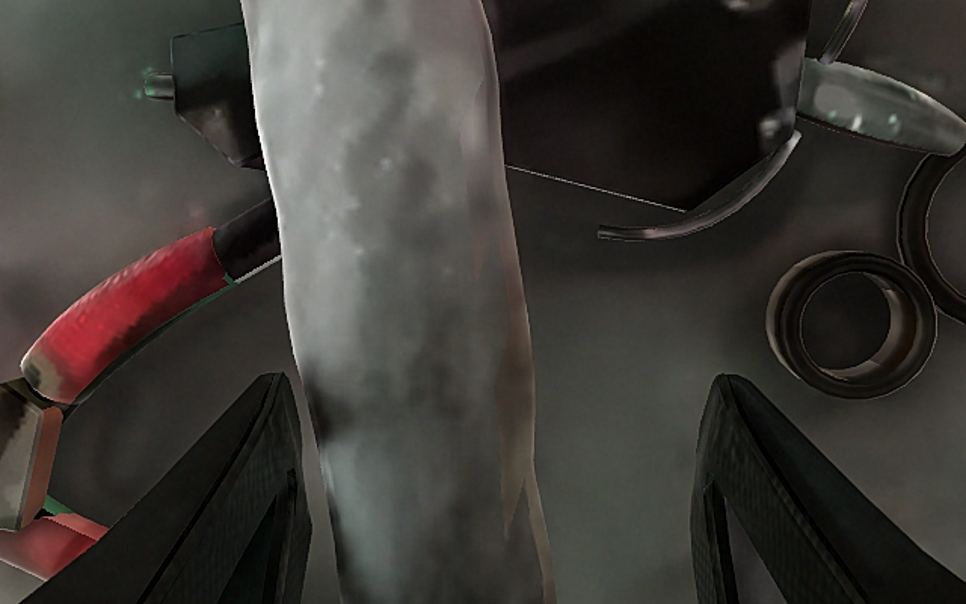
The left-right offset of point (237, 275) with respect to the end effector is 0.057 metres left.
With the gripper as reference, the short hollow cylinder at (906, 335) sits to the right.
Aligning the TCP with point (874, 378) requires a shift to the right.
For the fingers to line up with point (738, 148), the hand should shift 0.047 metres right.
